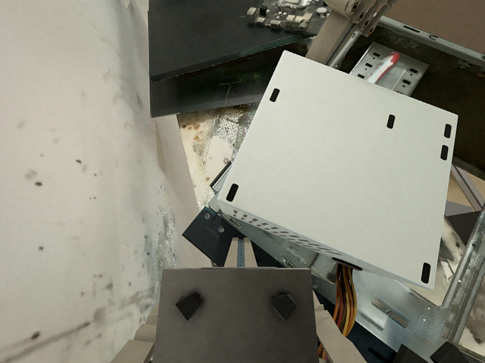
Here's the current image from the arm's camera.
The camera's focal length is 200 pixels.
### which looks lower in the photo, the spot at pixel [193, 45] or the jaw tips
The jaw tips

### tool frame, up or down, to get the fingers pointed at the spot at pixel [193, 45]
up

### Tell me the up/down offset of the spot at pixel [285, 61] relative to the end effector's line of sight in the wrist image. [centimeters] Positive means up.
15.0

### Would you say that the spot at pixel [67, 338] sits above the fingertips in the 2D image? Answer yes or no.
No

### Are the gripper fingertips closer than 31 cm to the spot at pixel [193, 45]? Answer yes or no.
No

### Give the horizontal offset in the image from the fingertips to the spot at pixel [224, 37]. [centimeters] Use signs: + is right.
-3.6

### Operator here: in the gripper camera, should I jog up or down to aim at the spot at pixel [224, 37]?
up

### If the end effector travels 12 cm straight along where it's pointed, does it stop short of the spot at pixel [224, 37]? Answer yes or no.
Yes

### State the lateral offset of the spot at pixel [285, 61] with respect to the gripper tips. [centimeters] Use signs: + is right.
3.6

